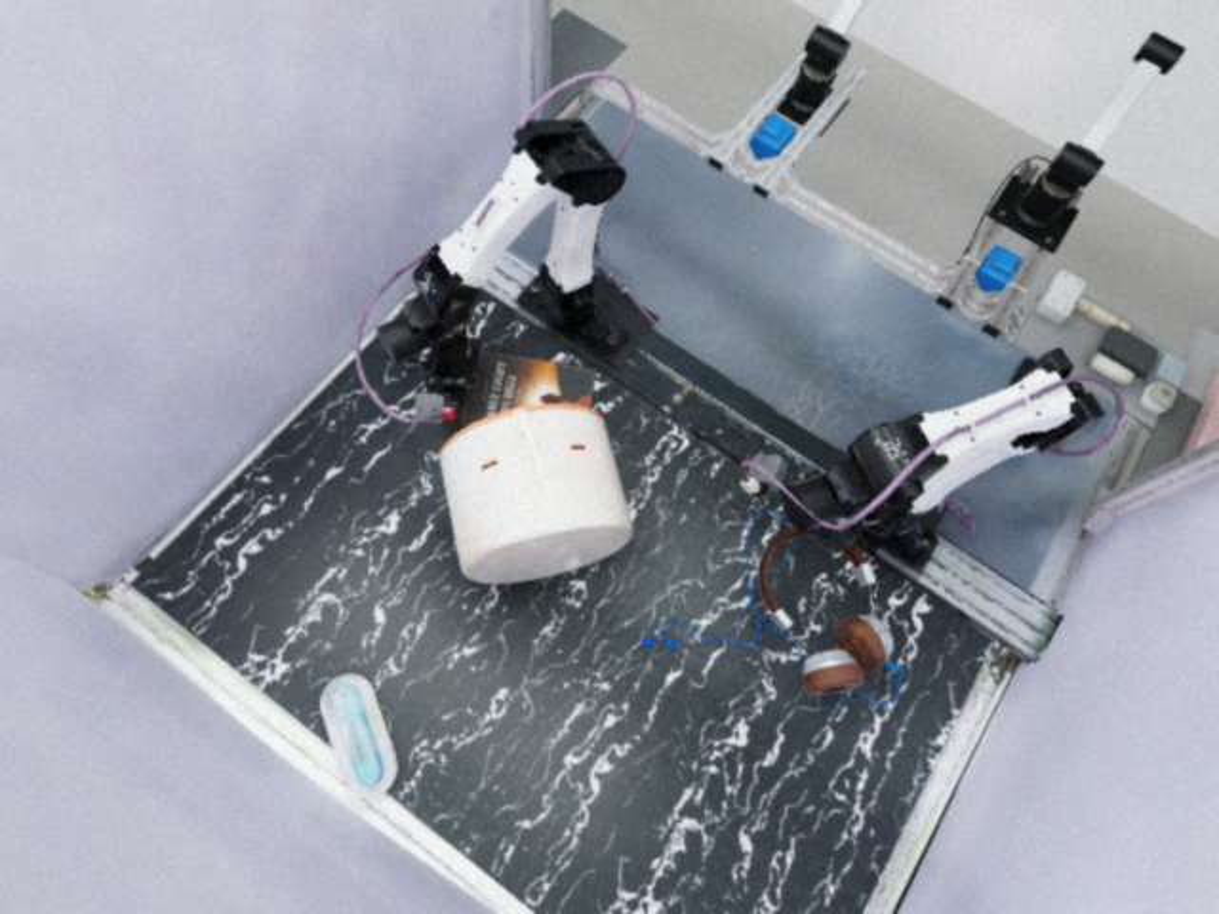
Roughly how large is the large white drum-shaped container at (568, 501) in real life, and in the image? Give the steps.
True span ≈ 22.8 cm
Opposite edges: (449, 512), (617, 470)
Span in pixels = √((617 − 449)² + (512 − 470)²) = 173 px
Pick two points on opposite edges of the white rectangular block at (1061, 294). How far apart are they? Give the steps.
True span ≈ 9.7 cm
Opposite edges: (1047, 319), (1072, 276)
Span in pixels = √((1072 − 1047)² + (319 − 276)²) = 50 px
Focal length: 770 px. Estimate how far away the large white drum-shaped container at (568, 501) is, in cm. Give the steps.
Distance from the camera = focal length × true span / span in pixels = 770 × 22.8 / 173 = 101.5 cm
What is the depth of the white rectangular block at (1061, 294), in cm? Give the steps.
Distance from the camera = focal length × true span / span in pixels = 770 × 9.7 / 50 = 149.4 cm
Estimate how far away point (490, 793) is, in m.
1.058
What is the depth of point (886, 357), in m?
1.380
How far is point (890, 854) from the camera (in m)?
1.074
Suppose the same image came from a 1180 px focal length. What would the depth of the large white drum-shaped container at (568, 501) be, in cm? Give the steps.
Distance from the camera = focal length × true span / span in pixels = 1180 × 22.8 / 173 = 155.5 cm
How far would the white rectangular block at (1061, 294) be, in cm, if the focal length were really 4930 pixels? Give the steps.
Distance from the camera = focal length × true span / span in pixels = 4930 × 9.7 / 50 = 956.4 cm
